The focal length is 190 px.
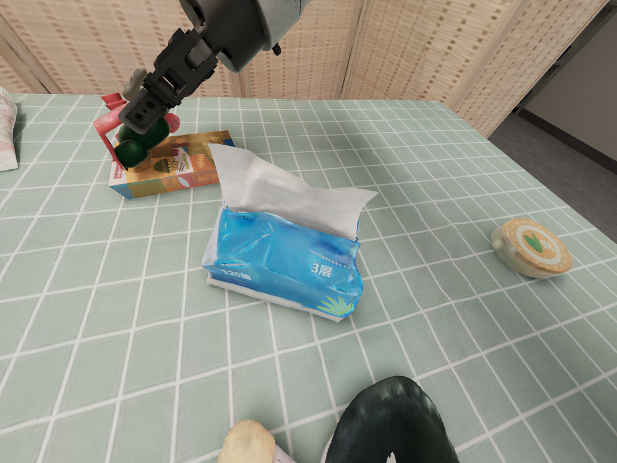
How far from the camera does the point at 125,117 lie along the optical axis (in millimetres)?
182

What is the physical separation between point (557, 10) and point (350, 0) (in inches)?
23.46

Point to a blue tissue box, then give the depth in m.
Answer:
(331, 286), 0.146 m

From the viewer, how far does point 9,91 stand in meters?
0.475

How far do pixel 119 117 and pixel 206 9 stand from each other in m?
0.127

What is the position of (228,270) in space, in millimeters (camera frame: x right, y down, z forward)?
(-68, 33, 163)

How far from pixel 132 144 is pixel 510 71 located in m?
1.053

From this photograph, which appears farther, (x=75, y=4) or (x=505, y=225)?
(x=75, y=4)

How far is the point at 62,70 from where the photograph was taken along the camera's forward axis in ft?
1.605

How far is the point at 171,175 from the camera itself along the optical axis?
23.5 cm

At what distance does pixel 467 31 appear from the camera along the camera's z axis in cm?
53.7

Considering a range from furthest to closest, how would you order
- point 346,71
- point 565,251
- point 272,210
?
point 346,71, point 565,251, point 272,210

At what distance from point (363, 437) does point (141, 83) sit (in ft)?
1.125

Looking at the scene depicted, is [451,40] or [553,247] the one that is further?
[451,40]

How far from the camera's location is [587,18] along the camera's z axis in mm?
618

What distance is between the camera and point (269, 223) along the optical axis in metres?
0.146

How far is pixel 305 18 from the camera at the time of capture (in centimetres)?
63.7

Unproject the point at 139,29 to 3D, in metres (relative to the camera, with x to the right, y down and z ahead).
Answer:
(-0.433, -0.516, 0.489)

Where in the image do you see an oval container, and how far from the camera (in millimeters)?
[502, 252], 247 millimeters
